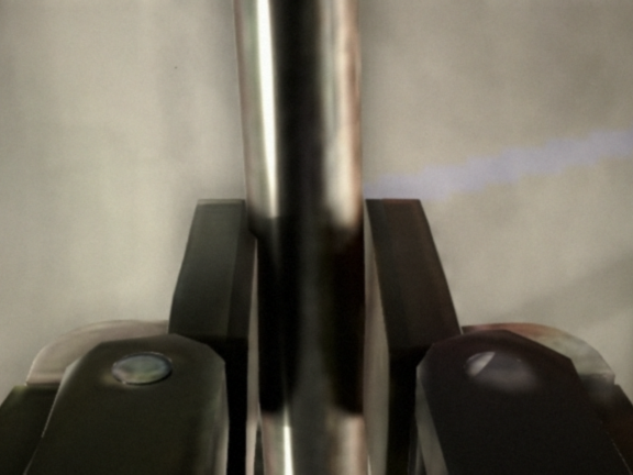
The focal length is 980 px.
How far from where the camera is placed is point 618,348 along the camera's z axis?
0.570 feet

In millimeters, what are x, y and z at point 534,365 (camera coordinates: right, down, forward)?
(16, 9, 73)

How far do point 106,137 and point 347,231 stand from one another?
3.8 cm

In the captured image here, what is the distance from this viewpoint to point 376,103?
5.34 inches

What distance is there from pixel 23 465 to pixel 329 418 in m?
0.043

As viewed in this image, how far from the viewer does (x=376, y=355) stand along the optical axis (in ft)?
0.311

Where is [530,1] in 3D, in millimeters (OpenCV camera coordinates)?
(30, -34, 141)

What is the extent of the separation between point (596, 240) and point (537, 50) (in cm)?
3.6

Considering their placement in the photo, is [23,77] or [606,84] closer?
[23,77]

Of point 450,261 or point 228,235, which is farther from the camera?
point 450,261

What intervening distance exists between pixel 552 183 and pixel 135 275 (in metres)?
0.067

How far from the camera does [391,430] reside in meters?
0.082

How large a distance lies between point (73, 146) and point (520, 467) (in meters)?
0.076

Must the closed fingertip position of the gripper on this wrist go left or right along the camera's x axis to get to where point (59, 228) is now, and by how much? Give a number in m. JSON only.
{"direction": "left", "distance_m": 0.031}

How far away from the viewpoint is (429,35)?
5.34 inches

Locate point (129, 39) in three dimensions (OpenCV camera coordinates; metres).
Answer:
(-0.023, -0.024, 0.118)

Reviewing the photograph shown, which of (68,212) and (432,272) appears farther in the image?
(68,212)

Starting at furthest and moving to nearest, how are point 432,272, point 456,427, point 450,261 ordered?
1. point 450,261
2. point 432,272
3. point 456,427

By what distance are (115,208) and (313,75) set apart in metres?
0.043

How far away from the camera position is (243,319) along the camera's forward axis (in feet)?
0.272

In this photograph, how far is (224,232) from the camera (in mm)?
100

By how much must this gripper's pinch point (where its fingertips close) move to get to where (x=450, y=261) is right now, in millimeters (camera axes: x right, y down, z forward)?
(21, -1, 34)

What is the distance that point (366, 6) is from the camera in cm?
13.0

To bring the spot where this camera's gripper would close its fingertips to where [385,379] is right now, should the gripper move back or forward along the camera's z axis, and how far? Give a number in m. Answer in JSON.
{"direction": "back", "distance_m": 0.033}

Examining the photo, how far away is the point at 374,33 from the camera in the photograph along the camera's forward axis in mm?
132

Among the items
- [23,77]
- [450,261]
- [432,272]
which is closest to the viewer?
[432,272]

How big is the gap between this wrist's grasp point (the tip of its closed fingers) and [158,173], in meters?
0.025
